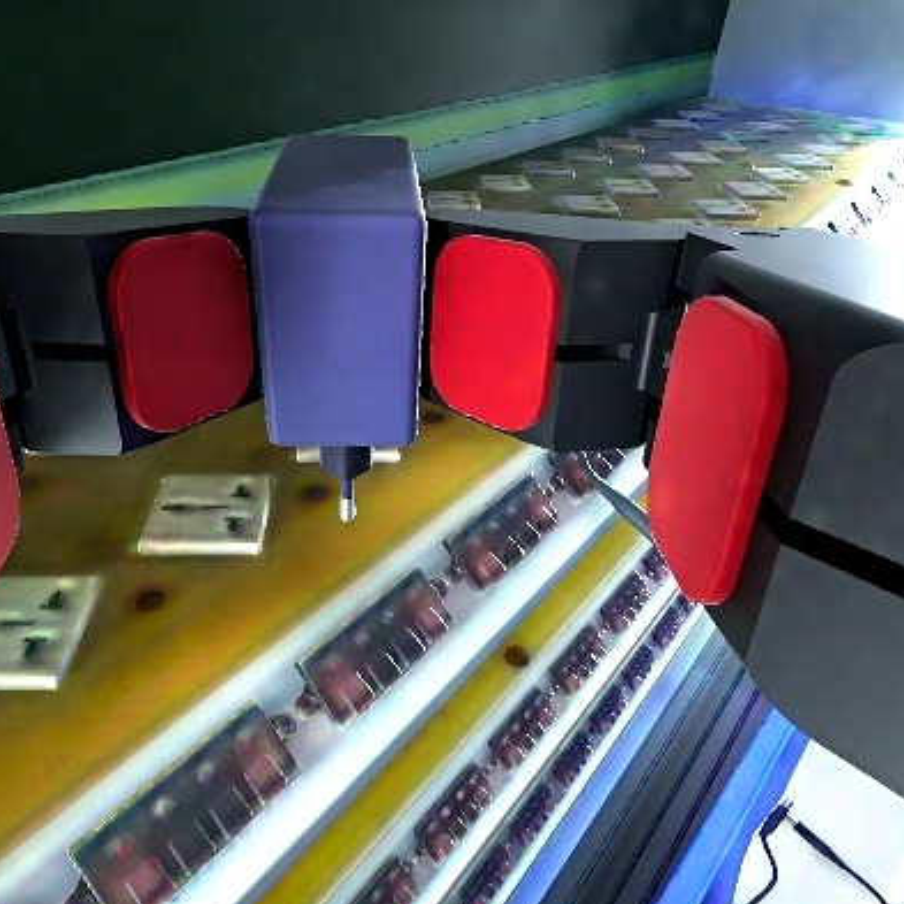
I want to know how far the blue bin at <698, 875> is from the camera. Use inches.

15

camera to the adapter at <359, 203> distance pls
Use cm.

13

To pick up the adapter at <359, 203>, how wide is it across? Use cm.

3

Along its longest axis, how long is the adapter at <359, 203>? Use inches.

3

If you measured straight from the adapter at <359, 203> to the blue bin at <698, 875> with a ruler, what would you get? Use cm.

43

